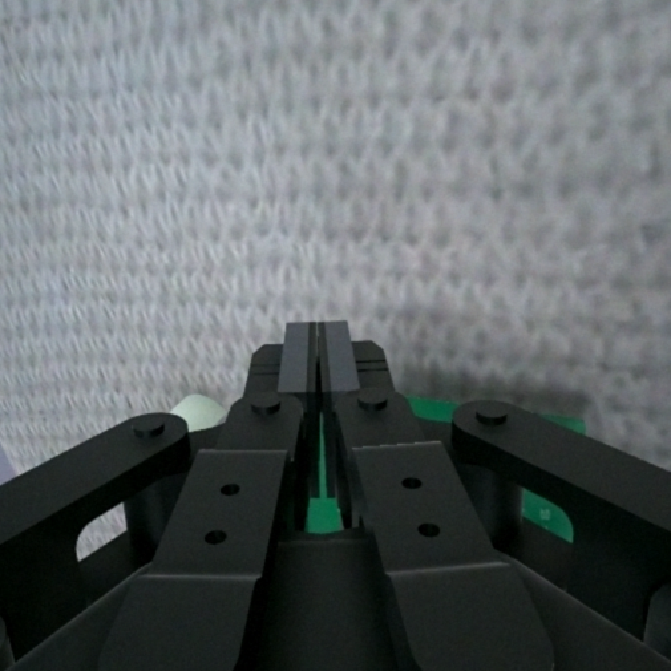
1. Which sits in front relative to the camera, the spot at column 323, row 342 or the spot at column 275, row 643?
The spot at column 275, row 643.
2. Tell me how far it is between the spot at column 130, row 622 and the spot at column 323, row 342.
8.5 cm.
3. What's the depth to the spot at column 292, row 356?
13.8 cm.
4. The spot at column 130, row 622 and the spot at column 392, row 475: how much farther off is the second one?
2.5 cm.
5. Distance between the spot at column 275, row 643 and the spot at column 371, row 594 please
1.2 cm.
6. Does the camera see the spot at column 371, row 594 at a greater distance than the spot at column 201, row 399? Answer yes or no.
No.
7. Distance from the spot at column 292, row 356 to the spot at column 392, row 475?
5.3 cm.
